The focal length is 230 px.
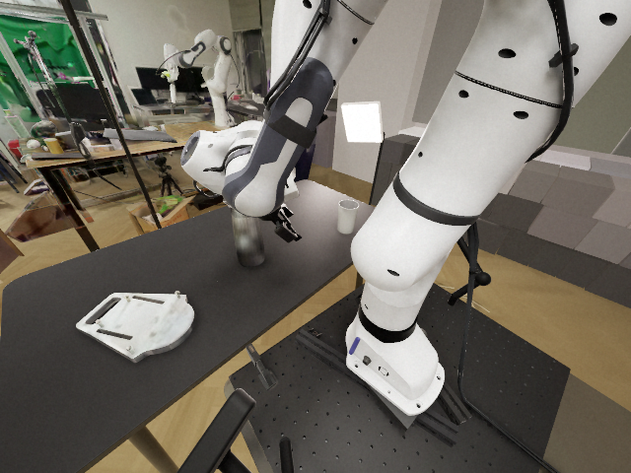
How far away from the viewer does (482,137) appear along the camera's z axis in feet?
0.72

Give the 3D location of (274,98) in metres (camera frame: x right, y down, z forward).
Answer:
(-0.045, -0.152, 0.256)

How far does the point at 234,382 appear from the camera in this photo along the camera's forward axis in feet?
1.70

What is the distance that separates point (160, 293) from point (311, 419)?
0.55 metres

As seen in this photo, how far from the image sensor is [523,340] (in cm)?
62.1

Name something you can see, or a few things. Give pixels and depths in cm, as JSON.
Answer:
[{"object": "white slab", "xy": [136, 315], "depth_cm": 61.7}, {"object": "lidded container", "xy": [253, 252], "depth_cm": 77.5}, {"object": "mug", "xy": [352, 206], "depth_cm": 99.0}]

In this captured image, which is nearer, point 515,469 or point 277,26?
point 277,26

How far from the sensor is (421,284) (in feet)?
1.31

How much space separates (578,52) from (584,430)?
71.2cm

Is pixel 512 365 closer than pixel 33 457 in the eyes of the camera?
No

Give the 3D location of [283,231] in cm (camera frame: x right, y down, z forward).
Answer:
(-7.8, -1.3, 57.0)

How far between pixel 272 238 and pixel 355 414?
2.111 feet

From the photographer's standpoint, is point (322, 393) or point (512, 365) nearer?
point (322, 393)

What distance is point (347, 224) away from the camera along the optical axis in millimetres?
961

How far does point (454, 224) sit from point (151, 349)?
67.0 centimetres

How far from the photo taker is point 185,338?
59.0 cm

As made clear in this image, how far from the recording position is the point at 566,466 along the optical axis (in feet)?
1.42

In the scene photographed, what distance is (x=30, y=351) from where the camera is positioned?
55.3cm
